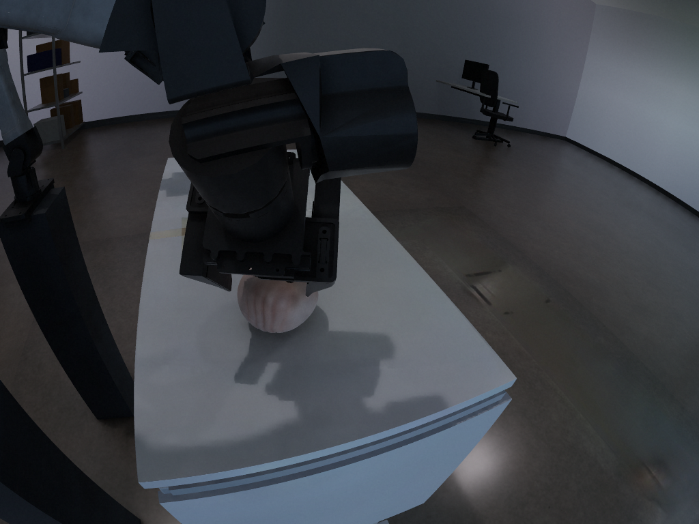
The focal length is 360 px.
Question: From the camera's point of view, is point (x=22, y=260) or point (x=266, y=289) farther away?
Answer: point (x=22, y=260)

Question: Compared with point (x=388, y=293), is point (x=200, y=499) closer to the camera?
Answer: yes

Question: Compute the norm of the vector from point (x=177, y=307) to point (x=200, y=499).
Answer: 22.5 cm

